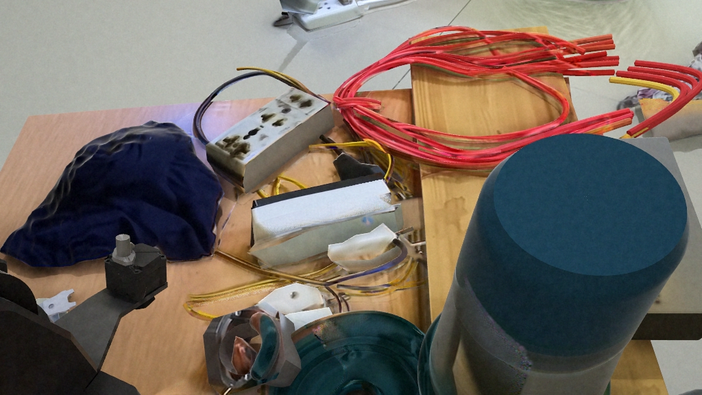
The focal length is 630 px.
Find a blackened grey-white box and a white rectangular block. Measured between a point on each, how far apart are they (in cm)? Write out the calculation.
Blackened grey-white box: pixel (232, 156), depth ~ 54.9 cm
White rectangular block: pixel (362, 197), depth ~ 48.7 cm
Difference in the image plane ~ 11.6 cm
Depth difference = 54.9 - 48.7 = 6.2 cm
Straight-line distance = sqrt(difference in the image plane**2 + depth difference**2) = sqrt(11.6**2 + 6.2**2) = 13.2 cm
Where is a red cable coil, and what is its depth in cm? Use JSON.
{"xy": [360, 110], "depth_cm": 59.1}
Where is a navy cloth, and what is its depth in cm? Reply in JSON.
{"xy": [102, 186], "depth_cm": 51.5}
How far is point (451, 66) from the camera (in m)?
0.602
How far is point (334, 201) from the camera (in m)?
0.488
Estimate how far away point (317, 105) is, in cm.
58.6
